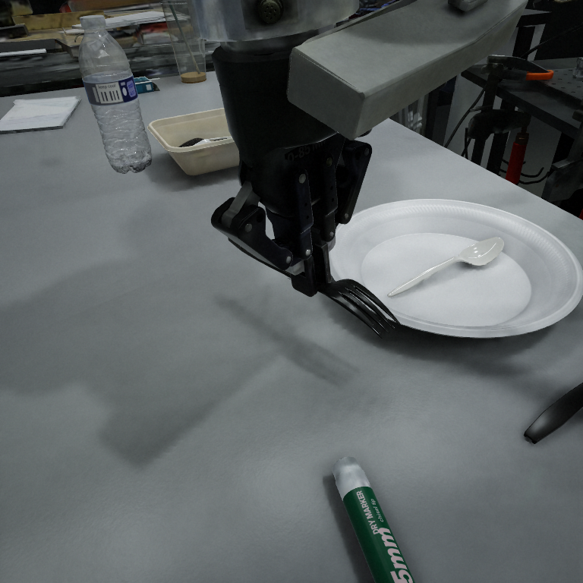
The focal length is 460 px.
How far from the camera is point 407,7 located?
0.21m

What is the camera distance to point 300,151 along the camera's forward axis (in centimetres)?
27.8

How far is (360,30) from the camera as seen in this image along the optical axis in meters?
0.19

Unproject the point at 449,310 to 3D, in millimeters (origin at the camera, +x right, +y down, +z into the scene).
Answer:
(138, 16, 400)

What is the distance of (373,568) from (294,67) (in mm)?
234

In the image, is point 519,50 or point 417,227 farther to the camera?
point 519,50

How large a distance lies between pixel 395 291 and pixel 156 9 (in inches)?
64.38

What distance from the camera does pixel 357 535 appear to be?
24.3cm

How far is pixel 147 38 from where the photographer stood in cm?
133.0

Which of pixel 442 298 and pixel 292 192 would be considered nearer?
pixel 292 192

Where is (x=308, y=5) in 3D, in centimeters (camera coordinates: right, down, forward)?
(0.8, -12.8, 20.4)

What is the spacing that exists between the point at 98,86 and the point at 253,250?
0.45 meters

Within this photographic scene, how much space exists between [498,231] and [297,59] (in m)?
0.37

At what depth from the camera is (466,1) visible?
0.665ft

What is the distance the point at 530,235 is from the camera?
17.83 inches

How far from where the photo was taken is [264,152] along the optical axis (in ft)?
0.84

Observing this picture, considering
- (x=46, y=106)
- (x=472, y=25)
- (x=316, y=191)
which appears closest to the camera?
(x=472, y=25)
